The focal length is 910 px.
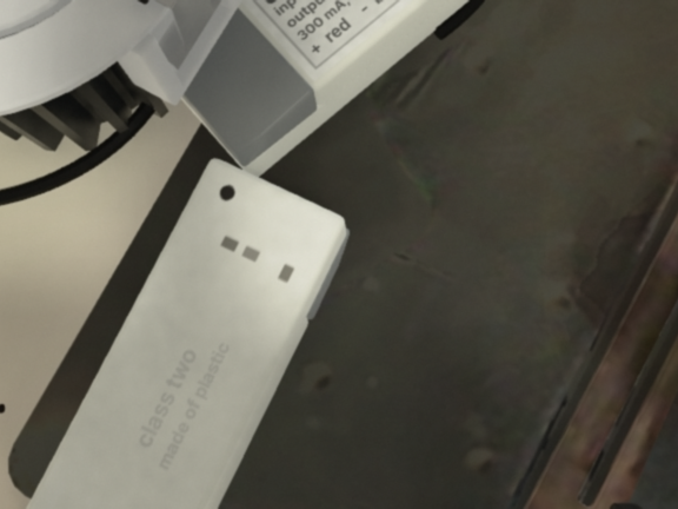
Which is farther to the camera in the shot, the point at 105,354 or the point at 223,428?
the point at 105,354

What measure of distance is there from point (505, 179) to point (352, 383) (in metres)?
0.06

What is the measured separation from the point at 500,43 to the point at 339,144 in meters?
0.04

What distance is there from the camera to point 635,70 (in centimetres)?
20.4

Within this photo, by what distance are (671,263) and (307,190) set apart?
8.0cm

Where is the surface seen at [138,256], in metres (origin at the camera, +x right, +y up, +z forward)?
(-0.044, 0.000, 0.201)

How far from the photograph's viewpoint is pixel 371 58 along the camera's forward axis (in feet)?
0.62

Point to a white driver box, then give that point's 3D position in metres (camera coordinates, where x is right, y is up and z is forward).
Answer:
(246, 256), at (-0.018, 0.000, 0.177)

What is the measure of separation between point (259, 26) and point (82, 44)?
0.156 ft

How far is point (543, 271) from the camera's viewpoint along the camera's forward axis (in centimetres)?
19.7

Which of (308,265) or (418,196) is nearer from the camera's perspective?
(308,265)

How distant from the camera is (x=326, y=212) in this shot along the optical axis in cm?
17.8

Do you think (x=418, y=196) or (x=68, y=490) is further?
(x=418, y=196)

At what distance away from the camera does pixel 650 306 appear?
0.19m

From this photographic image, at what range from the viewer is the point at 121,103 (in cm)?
20.2

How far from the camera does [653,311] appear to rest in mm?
188

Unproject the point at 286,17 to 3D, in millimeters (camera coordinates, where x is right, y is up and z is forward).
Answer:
(-11, 48, 185)

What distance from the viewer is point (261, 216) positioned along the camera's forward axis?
0.584 feet
